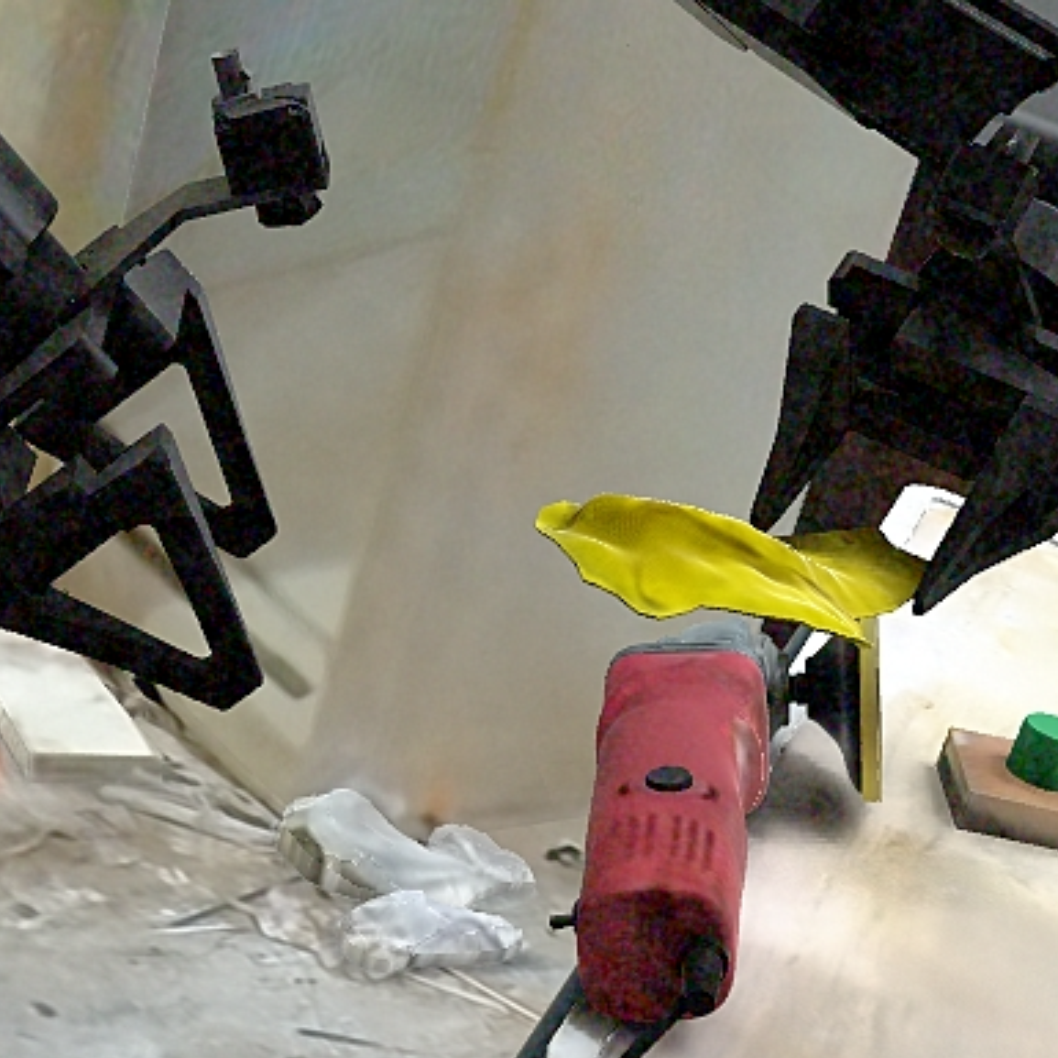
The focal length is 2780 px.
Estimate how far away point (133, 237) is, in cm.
73.1
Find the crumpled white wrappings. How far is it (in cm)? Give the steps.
Position in the image: (358, 839)
Edge pixels: (280, 822), (509, 892)
Apparent size = √((509 - 280)² + (892 - 822)²) = 239 px
True size ≈ 21.6 cm
Distance from the camera = focal length · true size / apparent size = 2780 · 21.6 / 239 = 251.2 cm
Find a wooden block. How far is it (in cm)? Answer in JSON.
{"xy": [1048, 820], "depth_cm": 118.7}
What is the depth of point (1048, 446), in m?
0.933
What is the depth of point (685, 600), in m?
0.868
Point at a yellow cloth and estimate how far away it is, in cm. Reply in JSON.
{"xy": [682, 553], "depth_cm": 88.7}
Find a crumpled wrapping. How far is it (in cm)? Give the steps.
Position in the image: (435, 935)
Edge pixels: (338, 936), (508, 921)
Apparent size = √((508 - 338)² + (936 - 921)²) = 171 px
True size ≈ 14.7 cm
Distance from the camera = focal length · true size / apparent size = 2780 · 14.7 / 171 = 239.0 cm
